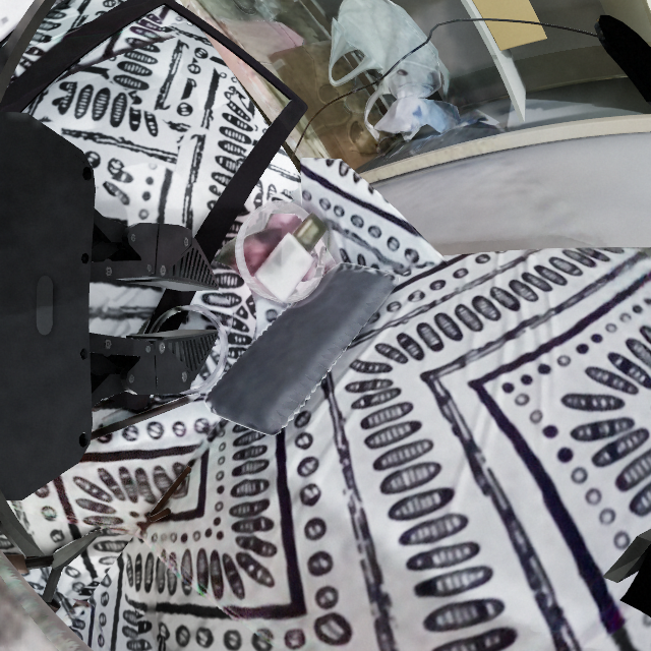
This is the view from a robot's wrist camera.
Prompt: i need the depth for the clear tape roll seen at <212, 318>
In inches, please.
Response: around 9.2 in

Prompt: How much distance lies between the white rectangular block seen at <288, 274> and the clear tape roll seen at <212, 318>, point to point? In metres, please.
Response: around 0.074 m

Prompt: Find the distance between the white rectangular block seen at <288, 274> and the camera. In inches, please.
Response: around 10.5 in

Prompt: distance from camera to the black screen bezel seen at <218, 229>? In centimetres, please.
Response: around 23.7 cm

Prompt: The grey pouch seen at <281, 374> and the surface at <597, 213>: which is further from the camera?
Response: the surface at <597, 213>

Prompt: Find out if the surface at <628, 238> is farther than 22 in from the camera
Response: no

